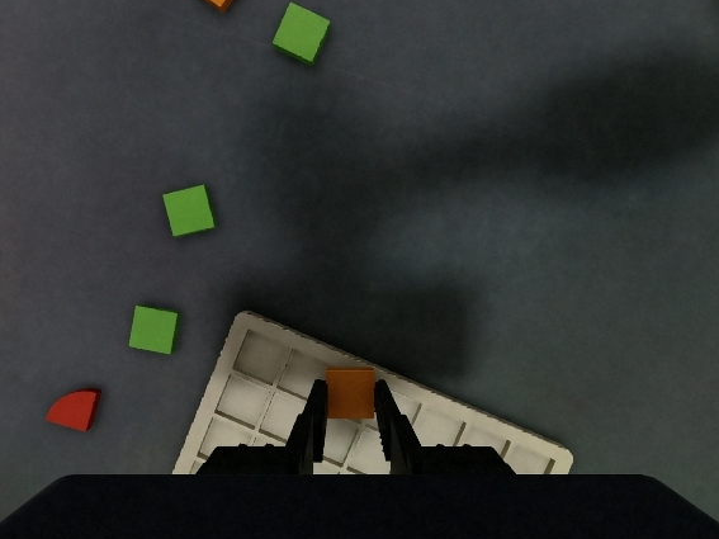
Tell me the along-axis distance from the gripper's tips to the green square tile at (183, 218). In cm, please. 2.2
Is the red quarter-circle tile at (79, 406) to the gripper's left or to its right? left
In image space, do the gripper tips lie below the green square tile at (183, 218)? yep
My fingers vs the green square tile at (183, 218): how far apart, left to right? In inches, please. 4.0 left
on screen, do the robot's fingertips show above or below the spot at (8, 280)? below
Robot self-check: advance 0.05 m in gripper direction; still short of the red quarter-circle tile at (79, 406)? nope
